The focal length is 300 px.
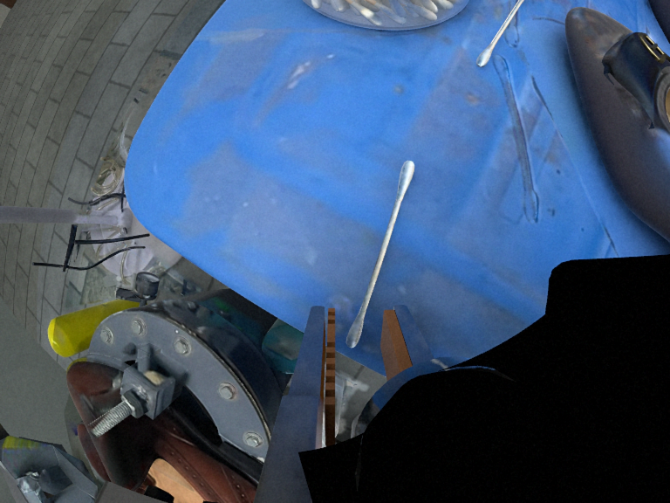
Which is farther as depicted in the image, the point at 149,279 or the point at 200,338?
the point at 149,279

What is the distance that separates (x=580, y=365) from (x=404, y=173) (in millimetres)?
93

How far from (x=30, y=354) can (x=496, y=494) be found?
135.0 cm

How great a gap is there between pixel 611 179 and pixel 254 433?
0.321 meters

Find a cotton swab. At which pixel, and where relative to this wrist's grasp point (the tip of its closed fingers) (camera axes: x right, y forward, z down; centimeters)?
(401, 189), offset (1.6, 1.1, -4.5)

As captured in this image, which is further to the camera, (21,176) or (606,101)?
(21,176)

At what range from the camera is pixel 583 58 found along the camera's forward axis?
0.073 meters

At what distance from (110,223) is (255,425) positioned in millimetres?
574

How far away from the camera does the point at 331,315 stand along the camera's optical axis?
0.269 feet

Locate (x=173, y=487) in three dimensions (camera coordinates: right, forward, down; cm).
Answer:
(-17.9, 22.8, 26.1)

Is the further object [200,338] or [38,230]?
[38,230]

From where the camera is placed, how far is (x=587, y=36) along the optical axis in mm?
66

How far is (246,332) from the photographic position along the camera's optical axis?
488mm

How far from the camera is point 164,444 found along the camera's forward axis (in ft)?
0.625

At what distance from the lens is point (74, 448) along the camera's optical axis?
0.320 m

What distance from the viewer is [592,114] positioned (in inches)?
3.24

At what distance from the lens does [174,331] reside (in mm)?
243

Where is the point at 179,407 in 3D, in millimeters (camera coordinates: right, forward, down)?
(-153, 242, 153)
